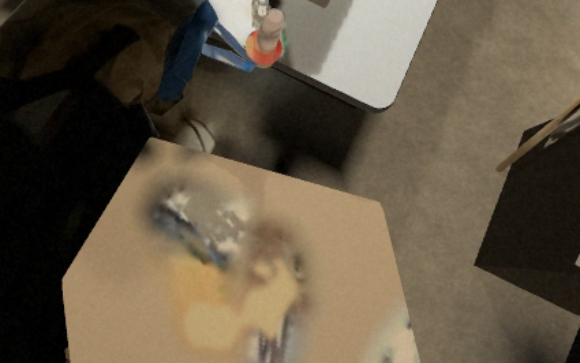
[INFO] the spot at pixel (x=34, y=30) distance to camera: 1464 millimeters
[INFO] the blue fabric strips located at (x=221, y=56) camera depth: 1044 millimeters
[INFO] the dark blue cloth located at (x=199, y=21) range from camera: 1062 millimeters
